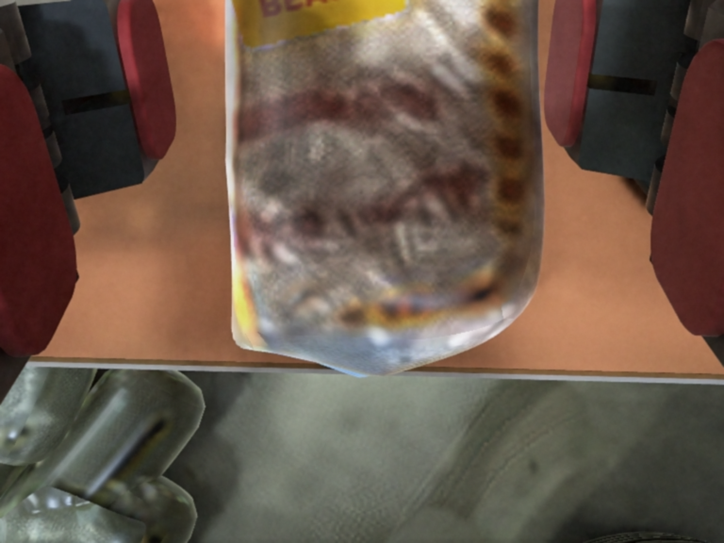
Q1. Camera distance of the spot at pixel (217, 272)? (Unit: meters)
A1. That's 0.243 meters.

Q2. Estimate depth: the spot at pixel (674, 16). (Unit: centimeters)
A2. Estimated at 11.4 centimeters.

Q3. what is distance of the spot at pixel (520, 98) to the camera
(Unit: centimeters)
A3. Estimated at 18.5 centimeters.

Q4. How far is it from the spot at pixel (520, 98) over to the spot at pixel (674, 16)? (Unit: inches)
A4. Estimated: 2.9 inches.

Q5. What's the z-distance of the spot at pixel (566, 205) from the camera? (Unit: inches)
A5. Close to 9.8 inches.

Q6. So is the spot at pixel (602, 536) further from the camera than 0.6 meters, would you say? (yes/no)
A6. no

